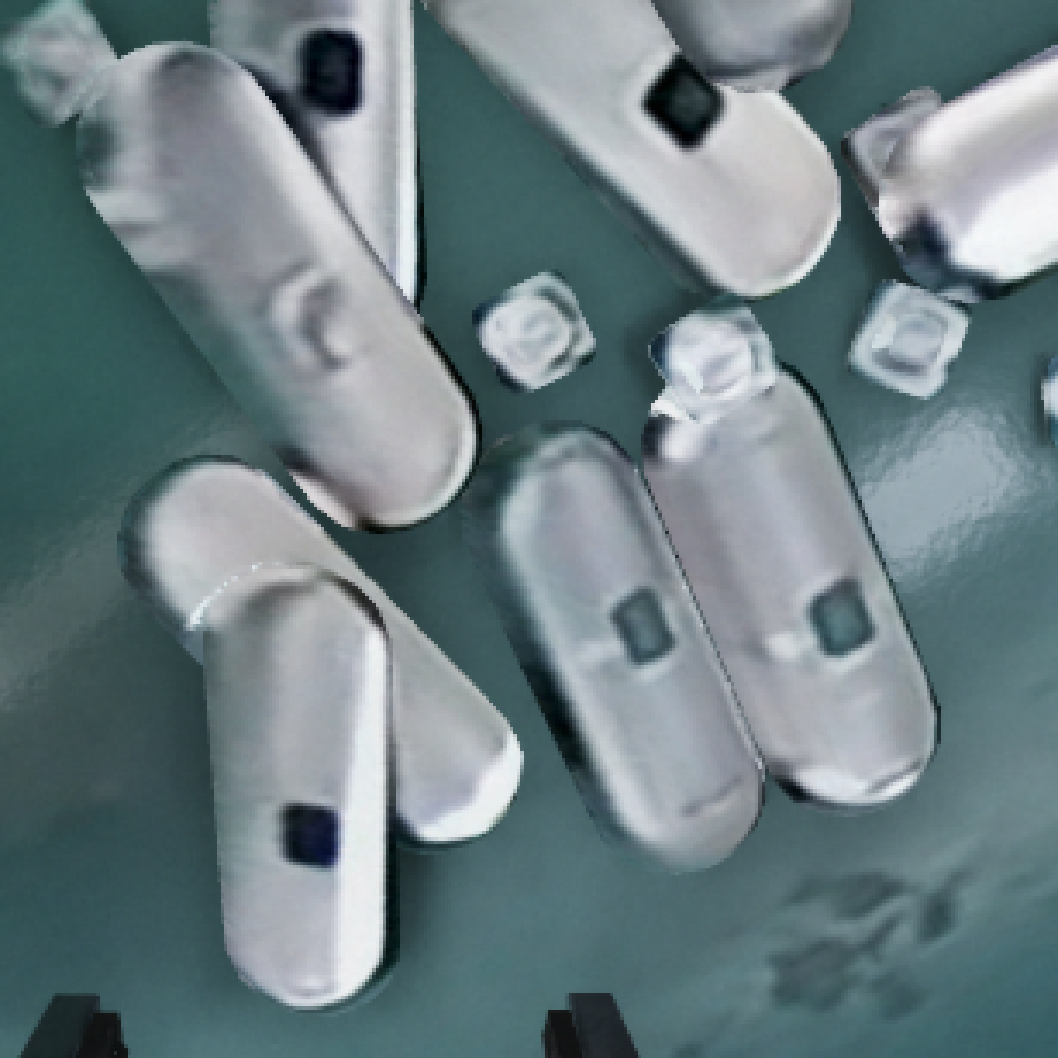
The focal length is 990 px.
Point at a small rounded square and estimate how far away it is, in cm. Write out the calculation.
Pixel: (911, 346)
Opposite edges: (858, 323), (957, 356)
Span in pixels = √((957 − 858)² + (356 − 323)²) = 104 px
Physical span ≈ 1.1 cm
Distance = focal length × physical span ÷ span in pixels = 990 × 1.1 ÷ 104 = 10.5 cm
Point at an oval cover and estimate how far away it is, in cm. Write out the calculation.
Pixel: (287, 908)
Opposite edges: (214, 794), (396, 787)
Span in pixels = √((396 − 214)² + (794 − 787)²) = 182 px
Physical span ≈ 2.0 cm
Distance = focal length × physical span ÷ span in pixels = 990 × 2.0 ÷ 182 = 10.9 cm
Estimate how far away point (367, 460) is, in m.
0.098
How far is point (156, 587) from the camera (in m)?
0.105
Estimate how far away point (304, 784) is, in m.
0.103
